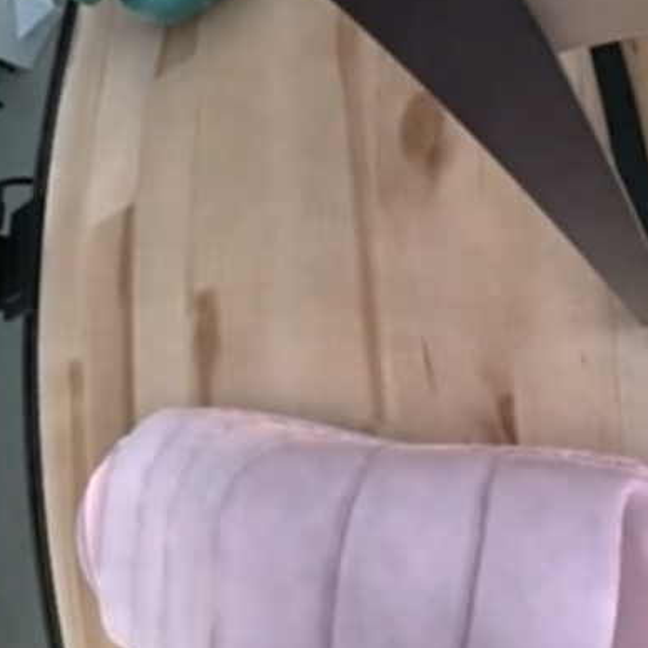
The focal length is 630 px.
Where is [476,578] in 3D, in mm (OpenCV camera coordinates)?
(24, 42, 95)

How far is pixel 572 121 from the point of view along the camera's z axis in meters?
0.052

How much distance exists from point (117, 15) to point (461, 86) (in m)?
0.382

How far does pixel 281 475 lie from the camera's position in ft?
0.390

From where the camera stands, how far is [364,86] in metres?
0.230

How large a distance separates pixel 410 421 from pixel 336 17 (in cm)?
16.9

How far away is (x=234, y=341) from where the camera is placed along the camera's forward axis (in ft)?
0.813

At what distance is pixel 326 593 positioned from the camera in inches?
4.10

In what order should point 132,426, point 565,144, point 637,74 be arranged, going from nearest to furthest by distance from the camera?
point 565,144 < point 637,74 < point 132,426

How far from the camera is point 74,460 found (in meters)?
0.307

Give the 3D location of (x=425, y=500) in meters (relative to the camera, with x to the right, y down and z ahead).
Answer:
(0.017, 0.031, 0.106)

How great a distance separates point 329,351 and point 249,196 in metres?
0.078

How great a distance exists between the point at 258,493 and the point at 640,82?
0.535 feet

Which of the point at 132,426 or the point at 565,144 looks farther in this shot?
the point at 132,426

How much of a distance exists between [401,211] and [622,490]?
13.6cm

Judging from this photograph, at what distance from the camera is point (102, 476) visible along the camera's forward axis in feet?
0.733

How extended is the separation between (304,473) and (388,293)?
0.338ft

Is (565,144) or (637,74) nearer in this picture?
(565,144)

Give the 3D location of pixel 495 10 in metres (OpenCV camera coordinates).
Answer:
(0.011, -0.021, 0.038)

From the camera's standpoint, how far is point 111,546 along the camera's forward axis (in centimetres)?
20.0

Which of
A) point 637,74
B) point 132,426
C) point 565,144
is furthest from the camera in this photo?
point 132,426

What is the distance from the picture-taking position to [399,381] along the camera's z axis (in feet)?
0.664
